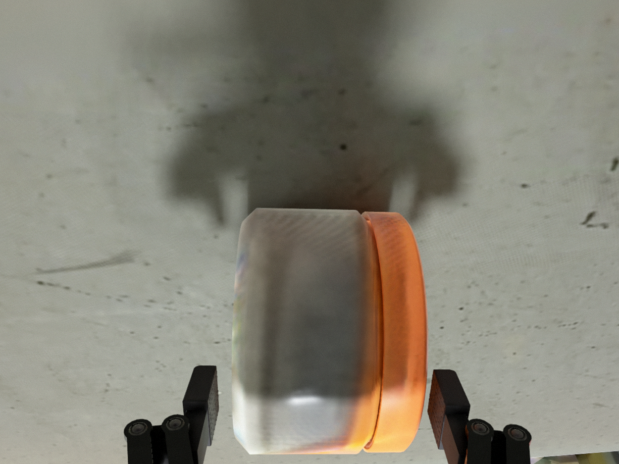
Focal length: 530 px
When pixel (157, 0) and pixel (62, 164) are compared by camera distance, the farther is pixel (62, 164).
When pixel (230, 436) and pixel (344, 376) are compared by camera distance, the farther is pixel (230, 436).
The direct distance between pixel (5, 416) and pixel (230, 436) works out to 13.5 cm.
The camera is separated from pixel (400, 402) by 16.7 cm.
